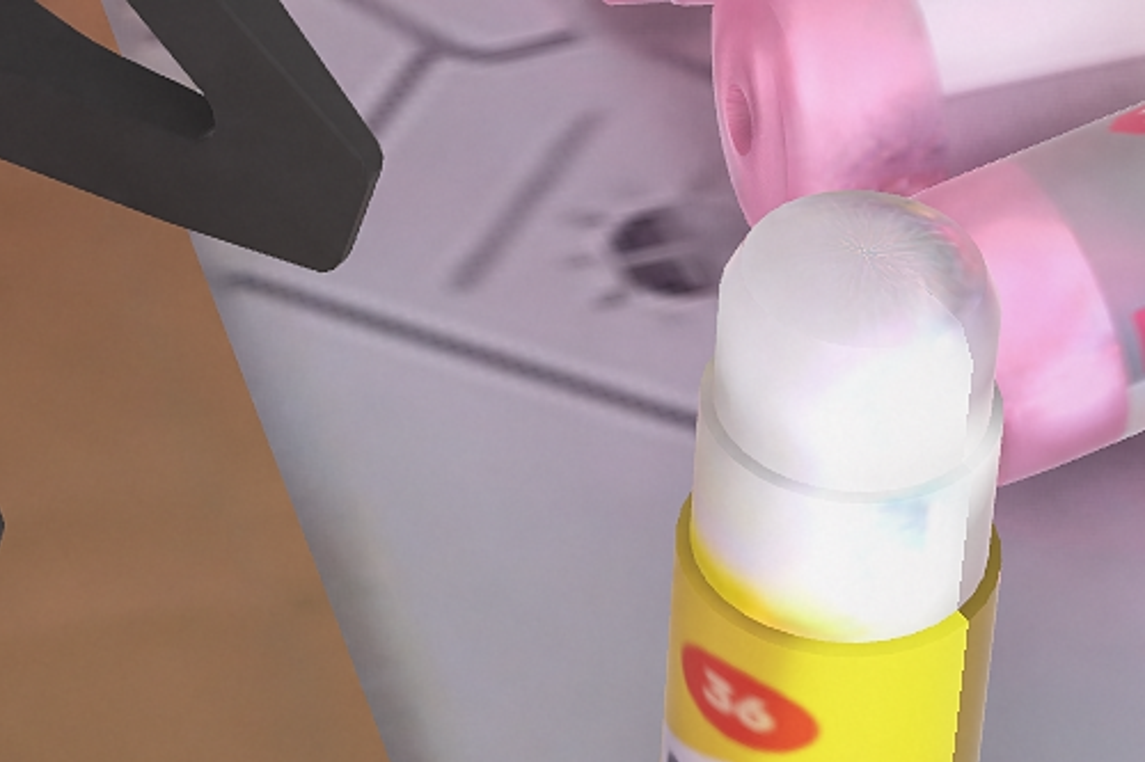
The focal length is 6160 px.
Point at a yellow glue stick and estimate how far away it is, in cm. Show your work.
Location: (843, 545)
Endpoints: (669, 638), (991, 659)
Apparent size = √((991 - 669)² + (659 - 638)²) = 323 px
Actual size ≈ 2.5 cm
Depth = focal length × actual size / apparent size = 6160 × 2.5 / 323 = 47.7 cm
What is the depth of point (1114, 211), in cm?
56.0
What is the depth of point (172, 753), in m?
0.541
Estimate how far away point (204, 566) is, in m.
0.559
